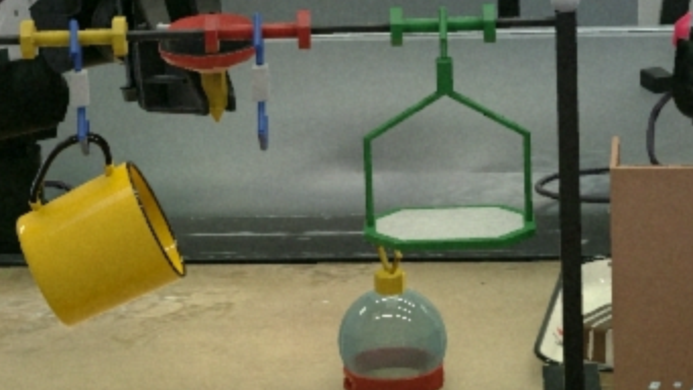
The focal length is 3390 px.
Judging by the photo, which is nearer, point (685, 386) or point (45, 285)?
point (685, 386)

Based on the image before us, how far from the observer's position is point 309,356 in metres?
2.544

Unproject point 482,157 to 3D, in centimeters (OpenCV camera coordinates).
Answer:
(12.2, -3.4, 302.9)

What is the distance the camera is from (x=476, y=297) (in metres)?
2.660

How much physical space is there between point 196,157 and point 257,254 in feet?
1.021

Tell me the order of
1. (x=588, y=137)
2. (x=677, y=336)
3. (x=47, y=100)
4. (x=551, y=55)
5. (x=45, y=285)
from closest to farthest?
(x=677, y=336) < (x=45, y=285) < (x=47, y=100) < (x=588, y=137) < (x=551, y=55)

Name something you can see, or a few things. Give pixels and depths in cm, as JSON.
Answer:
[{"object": "swing", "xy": [450, 218], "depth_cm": 232.0}, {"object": "yellow mug", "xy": [74, 246], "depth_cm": 228.0}, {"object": "clear globe ornament", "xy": [374, 340], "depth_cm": 243.1}]

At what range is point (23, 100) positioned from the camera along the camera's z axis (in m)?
2.752

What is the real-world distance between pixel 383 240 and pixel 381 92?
98.3 centimetres

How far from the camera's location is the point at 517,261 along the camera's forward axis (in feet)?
8.997

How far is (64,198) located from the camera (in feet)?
7.568

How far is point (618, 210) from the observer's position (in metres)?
2.021

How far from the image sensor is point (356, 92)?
10.698 feet

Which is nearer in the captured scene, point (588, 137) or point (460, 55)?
point (588, 137)

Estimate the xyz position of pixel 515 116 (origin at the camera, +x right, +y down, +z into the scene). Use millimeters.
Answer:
(157, -73, 3153)

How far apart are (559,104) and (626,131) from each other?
0.824 meters

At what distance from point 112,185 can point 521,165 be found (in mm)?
776

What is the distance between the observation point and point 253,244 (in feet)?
9.189
